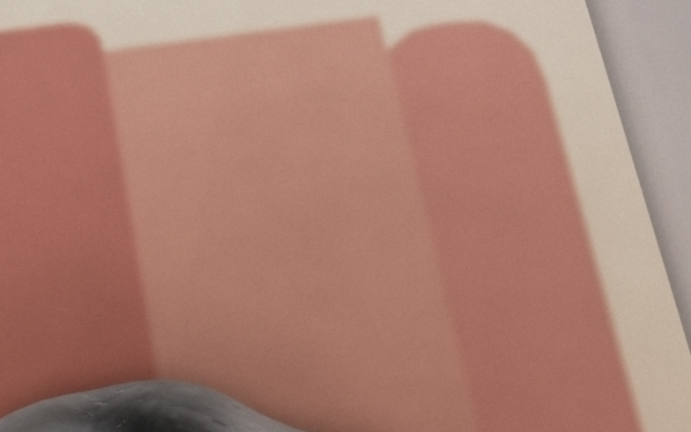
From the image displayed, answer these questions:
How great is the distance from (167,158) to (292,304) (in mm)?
21

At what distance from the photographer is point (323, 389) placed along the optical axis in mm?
110

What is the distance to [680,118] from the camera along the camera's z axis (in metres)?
0.13

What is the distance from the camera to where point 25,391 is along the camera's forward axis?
108 millimetres

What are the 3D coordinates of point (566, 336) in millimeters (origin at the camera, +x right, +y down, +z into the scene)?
(24, 13, 114)

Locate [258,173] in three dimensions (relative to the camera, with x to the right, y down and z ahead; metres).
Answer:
(-0.010, -0.005, 0.116)

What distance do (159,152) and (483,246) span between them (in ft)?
0.12

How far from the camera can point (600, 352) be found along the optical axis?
0.373 ft

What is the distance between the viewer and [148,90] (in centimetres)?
11.8

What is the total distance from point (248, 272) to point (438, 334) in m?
0.02

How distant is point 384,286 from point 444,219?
10 millimetres

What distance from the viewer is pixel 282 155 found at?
11.7cm

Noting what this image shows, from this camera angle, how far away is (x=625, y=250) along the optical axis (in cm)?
11.7

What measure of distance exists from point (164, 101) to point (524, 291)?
4.5 cm

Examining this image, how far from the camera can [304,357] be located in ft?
0.36

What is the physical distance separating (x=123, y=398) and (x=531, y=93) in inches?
2.41

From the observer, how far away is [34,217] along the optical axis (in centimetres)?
11.3

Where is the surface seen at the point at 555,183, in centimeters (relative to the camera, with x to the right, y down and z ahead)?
(2.3, -0.4, 11.8)
